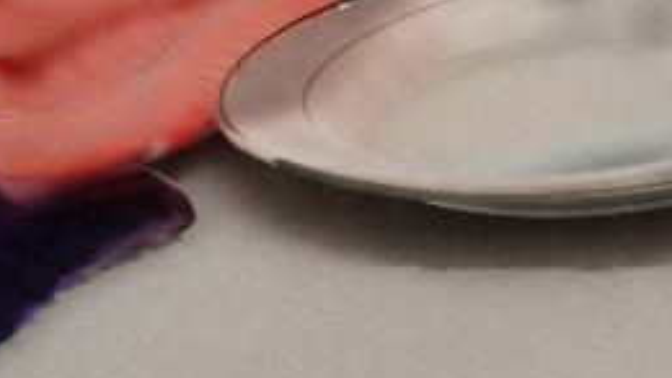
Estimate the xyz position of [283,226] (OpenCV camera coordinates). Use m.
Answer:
(-0.011, 0.007, 0.591)

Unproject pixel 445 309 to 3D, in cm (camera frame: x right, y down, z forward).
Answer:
(2.0, 2.2, 54.3)

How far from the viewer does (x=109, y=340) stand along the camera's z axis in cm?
54.8

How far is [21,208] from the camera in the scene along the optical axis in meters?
0.58

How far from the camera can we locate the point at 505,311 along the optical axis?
0.54 meters

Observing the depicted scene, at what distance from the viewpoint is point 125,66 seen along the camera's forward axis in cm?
64.4

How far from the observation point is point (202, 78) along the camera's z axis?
0.64 metres

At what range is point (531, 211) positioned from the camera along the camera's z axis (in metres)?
0.57

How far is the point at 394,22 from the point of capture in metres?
0.67

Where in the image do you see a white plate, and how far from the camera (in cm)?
(469, 47), 66.7 cm

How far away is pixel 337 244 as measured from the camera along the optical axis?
1.900ft

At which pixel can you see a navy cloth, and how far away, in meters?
(9,252), 0.570 meters
